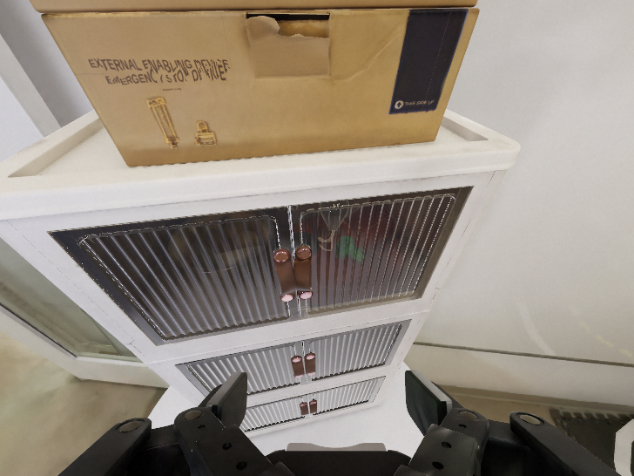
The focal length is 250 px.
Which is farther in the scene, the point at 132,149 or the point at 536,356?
the point at 536,356

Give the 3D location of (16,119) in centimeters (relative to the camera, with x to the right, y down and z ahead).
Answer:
(-55.5, -22.1, 45.7)

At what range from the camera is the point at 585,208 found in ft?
1.930

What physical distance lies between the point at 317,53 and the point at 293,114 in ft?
0.162

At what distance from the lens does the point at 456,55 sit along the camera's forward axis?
0.215 meters

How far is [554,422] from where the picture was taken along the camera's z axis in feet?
4.380

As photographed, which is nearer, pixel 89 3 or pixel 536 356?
pixel 89 3

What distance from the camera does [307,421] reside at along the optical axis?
740 millimetres

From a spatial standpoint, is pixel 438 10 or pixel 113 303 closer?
pixel 438 10

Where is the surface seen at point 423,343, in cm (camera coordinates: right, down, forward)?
(47.1, 46.3, 108.4)

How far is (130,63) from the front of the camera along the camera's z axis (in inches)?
6.88

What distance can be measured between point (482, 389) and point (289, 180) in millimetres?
1741

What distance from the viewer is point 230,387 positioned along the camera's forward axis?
11.3 cm

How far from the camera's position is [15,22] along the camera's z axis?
47.5 cm

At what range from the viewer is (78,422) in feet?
4.443

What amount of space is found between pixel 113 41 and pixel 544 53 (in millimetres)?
611

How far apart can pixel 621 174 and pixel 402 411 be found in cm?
82.1
